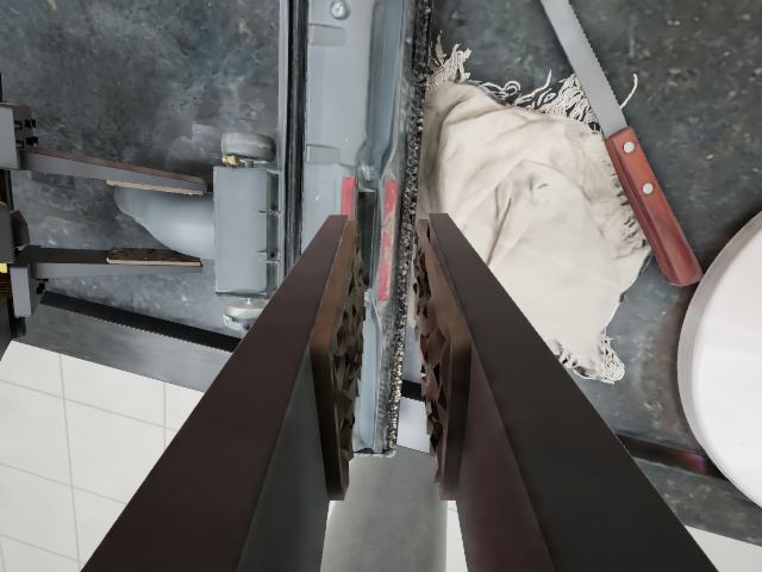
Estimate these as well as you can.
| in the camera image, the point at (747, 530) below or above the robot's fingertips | below |
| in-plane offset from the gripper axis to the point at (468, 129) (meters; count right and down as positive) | (+0.04, -0.02) |
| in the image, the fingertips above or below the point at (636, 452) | above |
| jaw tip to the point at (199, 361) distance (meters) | 0.25 |
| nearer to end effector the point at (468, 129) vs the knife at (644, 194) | point at (468, 129) |
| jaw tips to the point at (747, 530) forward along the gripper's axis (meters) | 0.08 |
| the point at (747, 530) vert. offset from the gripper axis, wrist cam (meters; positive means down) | +0.21 |
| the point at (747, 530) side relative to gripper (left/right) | right |
